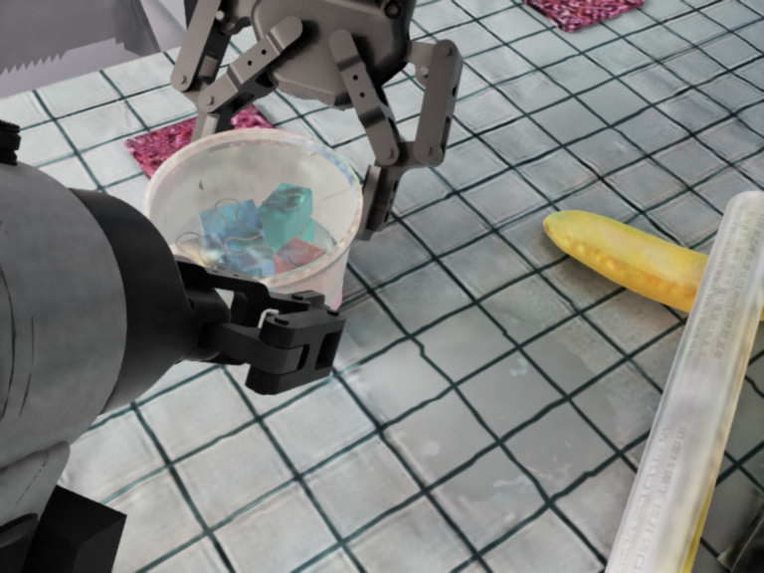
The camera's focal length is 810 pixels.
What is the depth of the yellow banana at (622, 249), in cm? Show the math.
True size ≈ 3.3 cm
Edge pixels: (611, 280), (631, 226)
Size in the image = √((631 - 611)² + (280 - 226)²) = 58 px
Depth = focal length × true size / size in the image = 810 × 3.3 / 58 = 46.1 cm
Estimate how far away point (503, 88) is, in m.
0.602
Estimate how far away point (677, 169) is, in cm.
56.1
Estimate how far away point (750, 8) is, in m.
0.713
